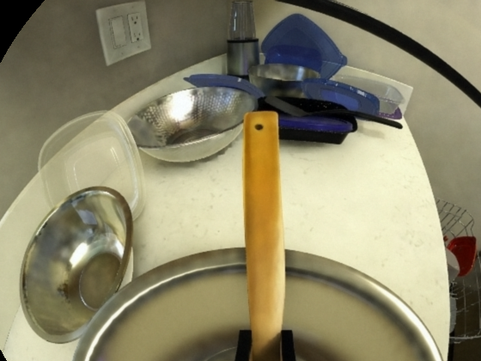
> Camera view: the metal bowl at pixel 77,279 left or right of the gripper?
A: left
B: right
A
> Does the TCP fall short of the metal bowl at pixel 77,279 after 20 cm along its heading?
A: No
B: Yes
A
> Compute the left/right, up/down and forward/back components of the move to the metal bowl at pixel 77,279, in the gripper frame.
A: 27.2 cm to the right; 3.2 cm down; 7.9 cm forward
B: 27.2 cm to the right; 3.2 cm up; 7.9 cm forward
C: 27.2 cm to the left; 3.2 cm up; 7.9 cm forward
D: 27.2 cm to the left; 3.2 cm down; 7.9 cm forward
D
